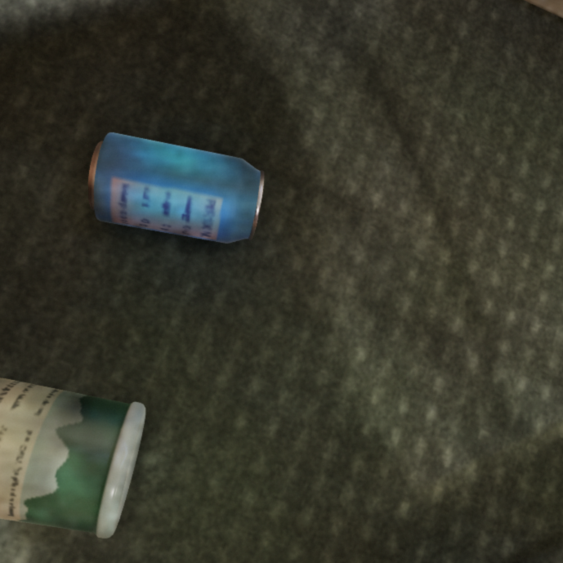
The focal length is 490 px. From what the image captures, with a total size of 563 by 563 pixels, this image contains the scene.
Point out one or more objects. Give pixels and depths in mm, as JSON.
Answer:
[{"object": "blue can", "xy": [140, 185], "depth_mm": 336}]

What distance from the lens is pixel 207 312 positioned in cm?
39.7

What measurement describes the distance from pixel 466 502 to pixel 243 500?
191 millimetres

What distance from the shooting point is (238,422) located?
0.391 m

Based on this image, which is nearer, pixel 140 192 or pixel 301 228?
pixel 140 192

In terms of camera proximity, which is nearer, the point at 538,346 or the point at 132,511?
the point at 132,511

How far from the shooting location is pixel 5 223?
0.377 metres

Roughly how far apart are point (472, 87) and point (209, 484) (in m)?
0.427

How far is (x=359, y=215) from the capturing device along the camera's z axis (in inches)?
17.03

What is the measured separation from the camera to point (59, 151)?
0.392 meters

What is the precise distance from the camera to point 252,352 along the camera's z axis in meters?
0.400

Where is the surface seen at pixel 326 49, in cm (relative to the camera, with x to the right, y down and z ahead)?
(4.1, -21.0, 44.7)

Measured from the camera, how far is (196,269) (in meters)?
0.400

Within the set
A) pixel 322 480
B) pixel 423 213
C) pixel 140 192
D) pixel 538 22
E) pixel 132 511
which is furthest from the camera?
pixel 538 22

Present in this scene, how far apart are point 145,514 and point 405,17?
1.607 feet

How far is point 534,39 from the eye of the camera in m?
0.489

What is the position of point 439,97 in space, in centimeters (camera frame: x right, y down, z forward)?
(14.7, -17.1, 46.2)

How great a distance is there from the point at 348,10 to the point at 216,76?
142 mm
